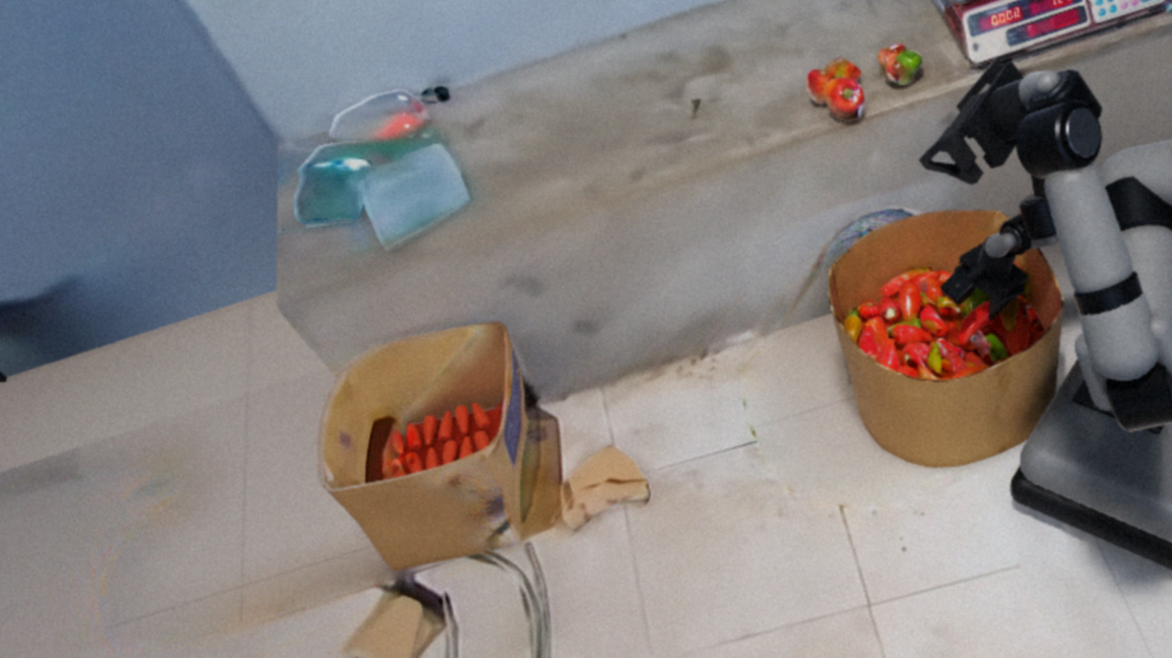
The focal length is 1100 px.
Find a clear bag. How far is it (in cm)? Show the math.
Pixel: (404, 117)
Endpoints: (332, 123), (425, 110)
Span in the image = √((425 - 332)² + (123 - 110)²) = 94 px
True span ≈ 18.1 cm
Distance from the camera = focal length · true span / span in the image = 1100 · 18.1 / 94 = 211.8 cm
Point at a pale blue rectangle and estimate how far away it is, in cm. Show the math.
Pixel: (393, 211)
Endpoints: (370, 219), (459, 168)
Span in the image = √((459 - 370)² + (219 - 168)²) = 103 px
True span ≈ 18.8 cm
Distance from the camera = focal length · true span / span in the image = 1100 · 18.8 / 103 = 200.8 cm
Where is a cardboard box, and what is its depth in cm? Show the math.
Pixel: (429, 514)
Endpoints: (401, 339), (447, 559)
Span in the image = √((447 - 401)² + (559 - 339)²) = 225 px
True span ≈ 42.9 cm
Distance from the camera = focal length · true span / span in the image = 1100 · 42.9 / 225 = 209.7 cm
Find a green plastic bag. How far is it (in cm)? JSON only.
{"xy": [329, 194], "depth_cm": 205.5}
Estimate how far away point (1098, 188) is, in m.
1.064
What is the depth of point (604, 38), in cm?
215.7
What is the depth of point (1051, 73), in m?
1.086
